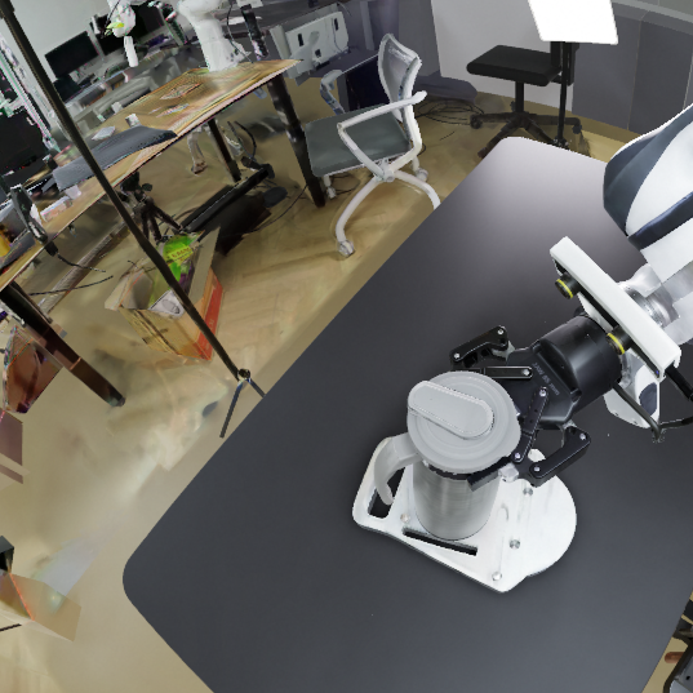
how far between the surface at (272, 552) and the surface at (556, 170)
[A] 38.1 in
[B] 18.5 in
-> A
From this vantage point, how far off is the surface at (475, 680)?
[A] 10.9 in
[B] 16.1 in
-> B
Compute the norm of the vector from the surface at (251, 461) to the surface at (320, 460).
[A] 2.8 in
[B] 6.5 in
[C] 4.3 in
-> C
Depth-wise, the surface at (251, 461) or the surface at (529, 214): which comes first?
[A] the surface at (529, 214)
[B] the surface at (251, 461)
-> B
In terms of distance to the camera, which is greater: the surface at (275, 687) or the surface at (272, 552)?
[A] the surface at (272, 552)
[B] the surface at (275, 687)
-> A
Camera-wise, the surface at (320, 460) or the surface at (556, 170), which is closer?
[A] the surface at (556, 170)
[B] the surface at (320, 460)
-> B
